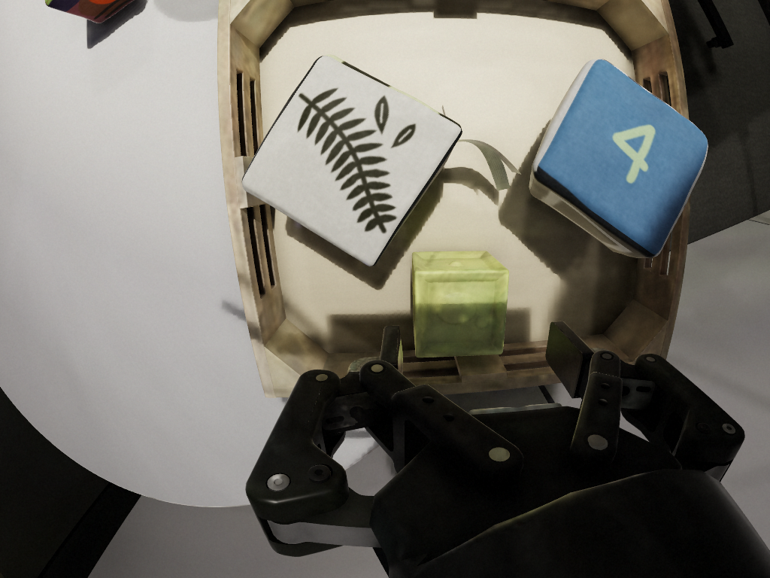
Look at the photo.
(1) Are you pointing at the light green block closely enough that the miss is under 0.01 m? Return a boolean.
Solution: false
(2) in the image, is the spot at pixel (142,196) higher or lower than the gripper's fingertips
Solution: higher
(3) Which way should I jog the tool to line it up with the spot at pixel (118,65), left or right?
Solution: left
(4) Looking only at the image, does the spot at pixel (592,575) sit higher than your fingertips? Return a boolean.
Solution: false
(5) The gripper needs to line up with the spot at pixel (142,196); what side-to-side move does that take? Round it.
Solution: left 0.25 m
